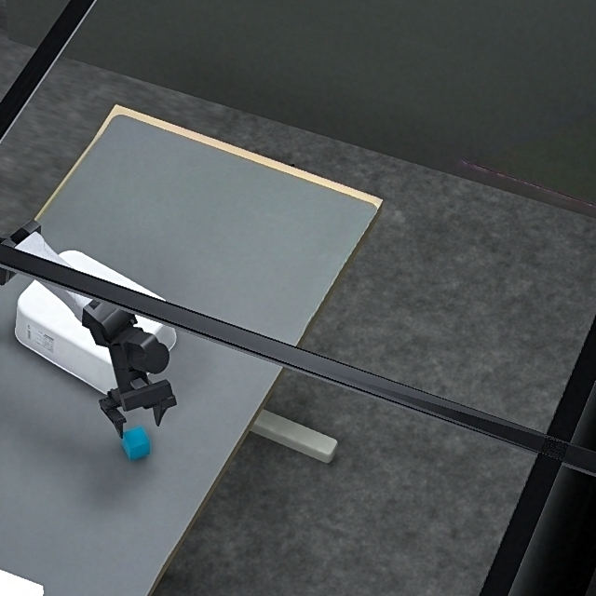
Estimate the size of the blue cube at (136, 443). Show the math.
Real size ≈ 5.4 cm
Opposite edges: (131, 429), (141, 457)
Size in pixels = √((141 − 131)² + (457 − 429)²) = 30 px
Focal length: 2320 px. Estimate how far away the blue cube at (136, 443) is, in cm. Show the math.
Depth = focal length × real size / size in pixels = 2320 × 5.4 / 30 = 417.6 cm
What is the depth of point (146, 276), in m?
4.622
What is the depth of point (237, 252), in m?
4.672
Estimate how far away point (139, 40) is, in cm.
591.9
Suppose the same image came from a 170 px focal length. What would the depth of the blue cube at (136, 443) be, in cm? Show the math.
Depth = focal length × real size / size in pixels = 170 × 5.4 / 30 = 30.6 cm
